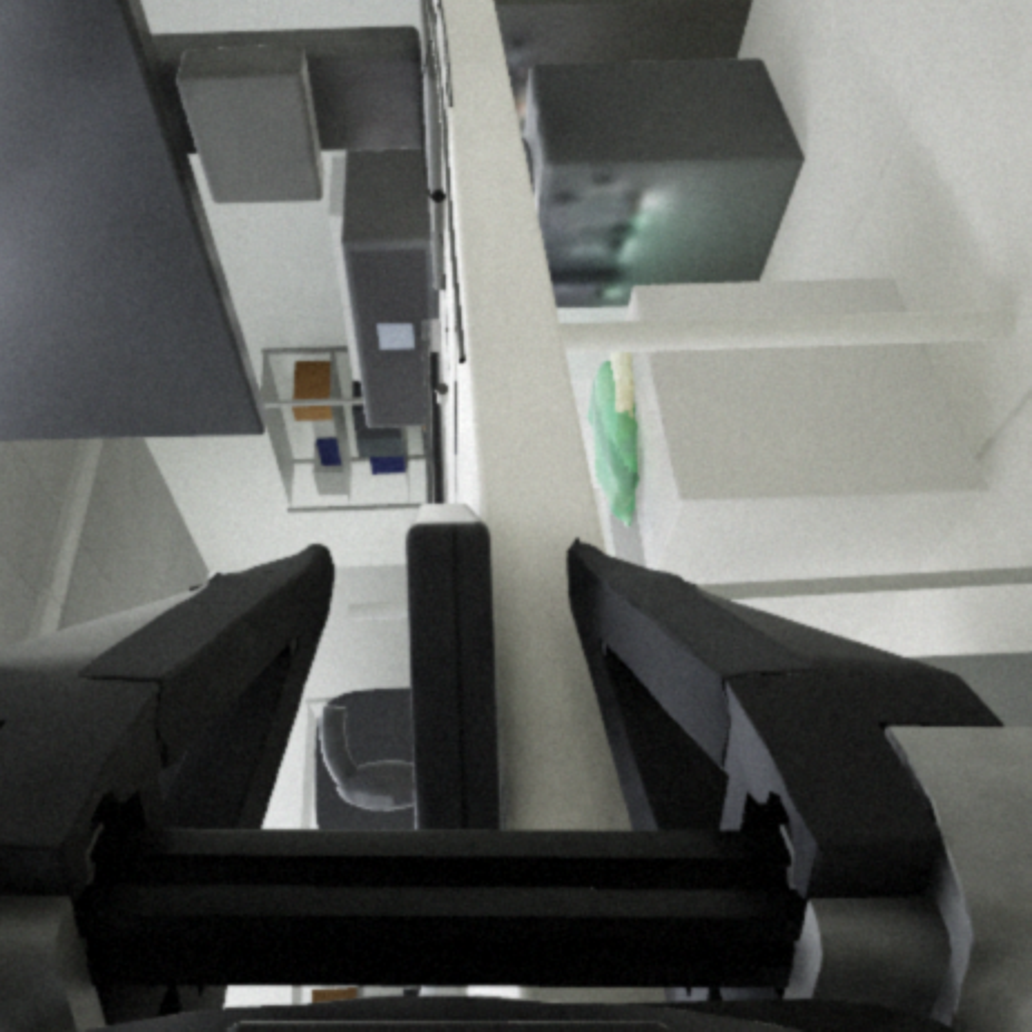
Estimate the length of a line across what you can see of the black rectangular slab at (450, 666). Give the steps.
Actual size ~ 1.4 cm
Edge pixels: (410, 668), (494, 665)
Size in pixels = sqrt((494 - 410)**2 + (668 - 665)**2) = 84 px
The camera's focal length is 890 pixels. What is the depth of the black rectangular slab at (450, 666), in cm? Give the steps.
Distance = focal length * actual size / size in pixels = 890 * 1.4 / 84 = 14.8 cm
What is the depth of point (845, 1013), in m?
0.070
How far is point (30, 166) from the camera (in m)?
0.516
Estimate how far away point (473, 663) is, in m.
0.144
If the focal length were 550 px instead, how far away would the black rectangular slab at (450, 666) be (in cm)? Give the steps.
Distance = focal length * actual size / size in pixels = 550 * 1.4 / 84 = 9.2 cm
